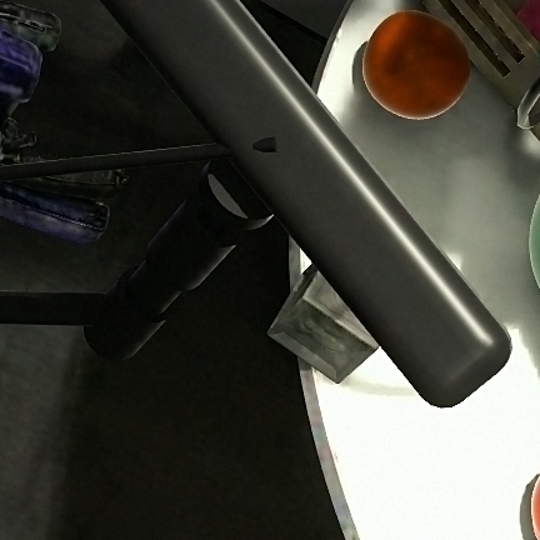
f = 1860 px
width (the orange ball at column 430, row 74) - 7.1 cm
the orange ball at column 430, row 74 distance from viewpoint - 119.8 cm
